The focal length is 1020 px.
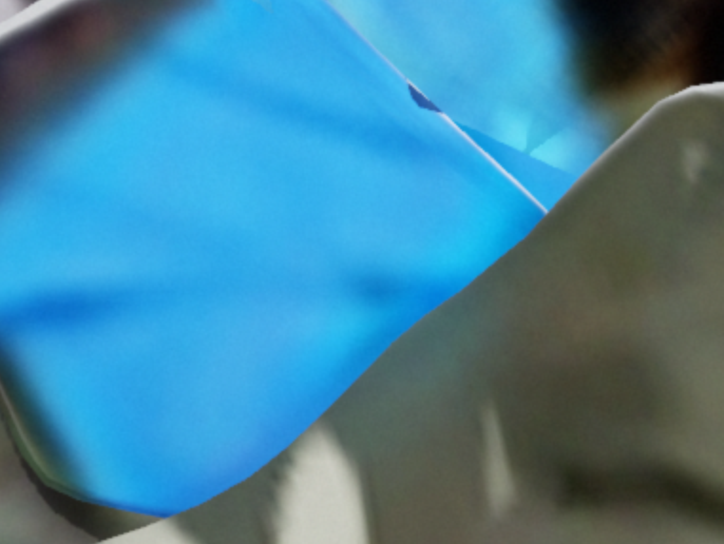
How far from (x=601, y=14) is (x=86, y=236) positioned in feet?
0.25

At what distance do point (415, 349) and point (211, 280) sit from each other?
3.0 centimetres

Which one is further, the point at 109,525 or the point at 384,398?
the point at 109,525

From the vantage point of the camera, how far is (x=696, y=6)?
0.448 feet

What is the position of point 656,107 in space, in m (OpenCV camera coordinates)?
(0.038, -0.021, 0.126)

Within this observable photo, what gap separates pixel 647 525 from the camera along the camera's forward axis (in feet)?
0.36

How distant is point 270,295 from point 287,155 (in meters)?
0.02

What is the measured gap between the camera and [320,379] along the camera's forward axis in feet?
0.42

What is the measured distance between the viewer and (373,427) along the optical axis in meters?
0.12

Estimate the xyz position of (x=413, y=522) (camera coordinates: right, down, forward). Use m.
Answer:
(0.006, 0.027, 0.113)

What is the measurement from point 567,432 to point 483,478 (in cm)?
1.1

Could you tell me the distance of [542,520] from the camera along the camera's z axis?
4.45 inches

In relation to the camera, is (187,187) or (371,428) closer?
(371,428)

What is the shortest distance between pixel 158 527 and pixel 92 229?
42 mm

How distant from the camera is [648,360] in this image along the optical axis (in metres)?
0.12

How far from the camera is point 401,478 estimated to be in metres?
0.11

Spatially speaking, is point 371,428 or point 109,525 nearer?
point 371,428

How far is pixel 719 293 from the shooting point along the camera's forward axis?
11.7 cm

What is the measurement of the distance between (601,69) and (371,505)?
75mm

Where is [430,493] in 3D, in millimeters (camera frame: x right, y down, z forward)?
(8, 24, 114)

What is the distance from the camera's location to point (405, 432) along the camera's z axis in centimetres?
11.5
